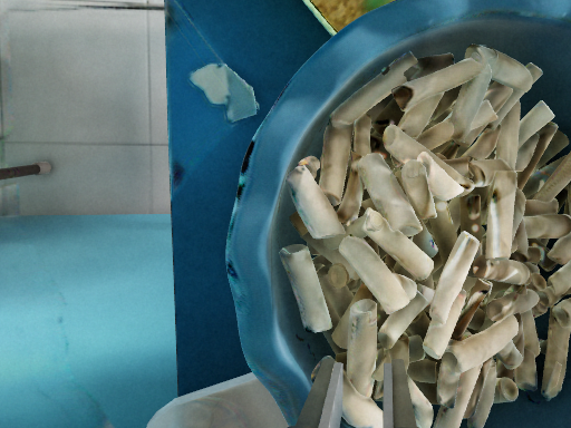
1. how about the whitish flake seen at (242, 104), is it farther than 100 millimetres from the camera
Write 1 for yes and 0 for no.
1
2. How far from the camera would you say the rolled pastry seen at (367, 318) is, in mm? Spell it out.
One hundred eighty-nine millimetres
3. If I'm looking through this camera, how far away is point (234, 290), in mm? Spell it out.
One hundred ninety-six millimetres
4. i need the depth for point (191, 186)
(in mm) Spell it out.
Two hundred eighty-five millimetres
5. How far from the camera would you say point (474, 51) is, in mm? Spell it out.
One hundred seventy-one millimetres
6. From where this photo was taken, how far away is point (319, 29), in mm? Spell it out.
Two hundred fifty-three millimetres
